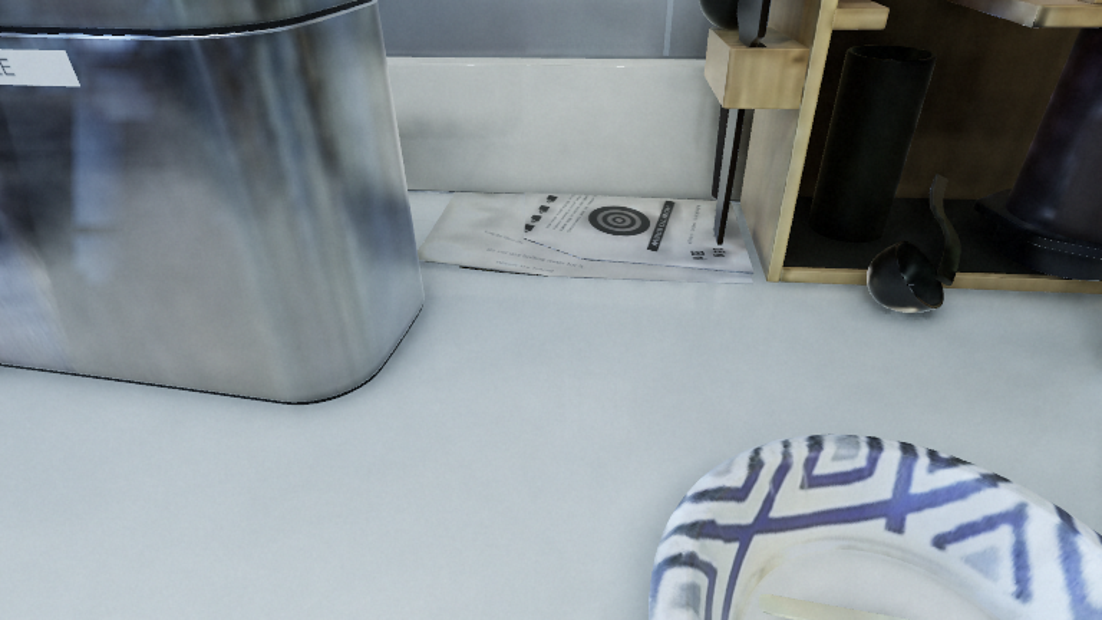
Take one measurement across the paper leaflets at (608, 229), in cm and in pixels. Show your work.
Real size: about 15.4 cm
Edges: (525, 225), (743, 237)
Size in pixels = sqrt((743 - 525)^2 + (237 - 225)^2) = 218 px
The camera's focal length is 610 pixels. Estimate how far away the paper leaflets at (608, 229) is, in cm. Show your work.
Distance = focal length * real size / size in pixels = 610 * 15.4 / 218 = 43.1 cm
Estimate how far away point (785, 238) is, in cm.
36.3
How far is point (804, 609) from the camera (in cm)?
19.8
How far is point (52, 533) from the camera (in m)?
0.24
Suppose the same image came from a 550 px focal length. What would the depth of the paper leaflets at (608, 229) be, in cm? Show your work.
Distance = focal length * real size / size in pixels = 550 * 15.4 / 218 = 38.9 cm
